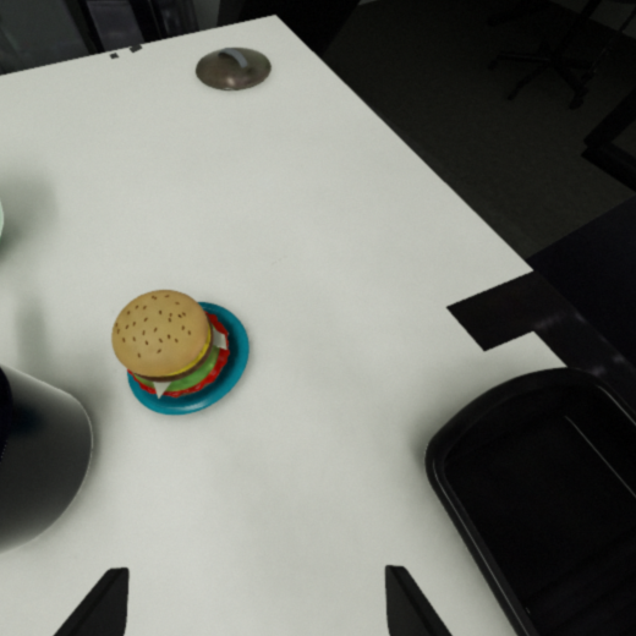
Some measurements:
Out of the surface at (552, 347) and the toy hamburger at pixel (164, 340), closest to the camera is the toy hamburger at pixel (164, 340).
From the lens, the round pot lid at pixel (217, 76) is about 40.9 cm away.
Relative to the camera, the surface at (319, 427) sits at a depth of 21.2 cm.
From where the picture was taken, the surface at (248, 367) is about 22.4 cm away.
